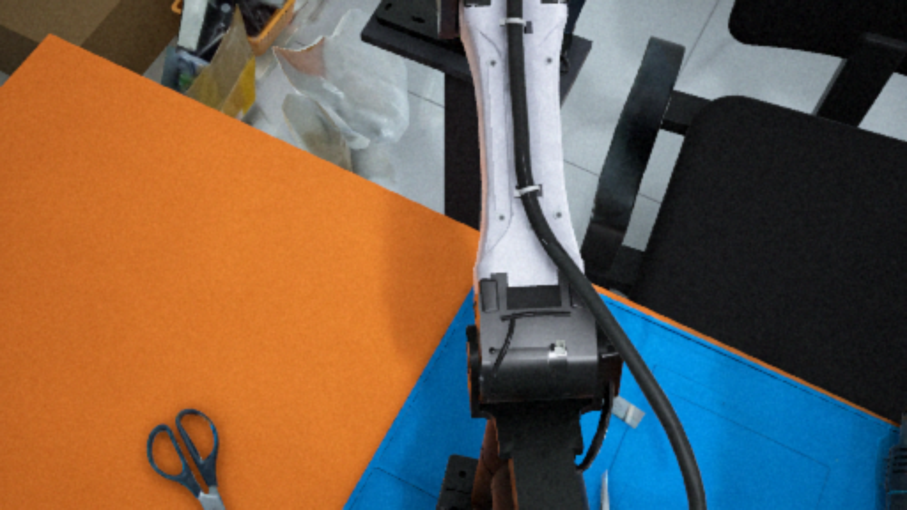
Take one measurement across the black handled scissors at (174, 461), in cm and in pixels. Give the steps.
Real size: about 5.7 cm
Opposite edges: (148, 463), (217, 458)
Apparent size = sqrt((217 - 148)^2 + (463 - 458)^2) = 69 px
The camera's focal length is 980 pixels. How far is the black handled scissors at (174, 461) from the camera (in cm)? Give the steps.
Depth = focal length * real size / apparent size = 980 * 5.7 / 69 = 81.0 cm
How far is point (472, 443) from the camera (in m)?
0.83
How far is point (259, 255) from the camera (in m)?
0.92
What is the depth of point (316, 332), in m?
0.88
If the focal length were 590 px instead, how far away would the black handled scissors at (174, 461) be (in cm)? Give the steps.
Depth = focal length * real size / apparent size = 590 * 5.7 / 69 = 48.7 cm
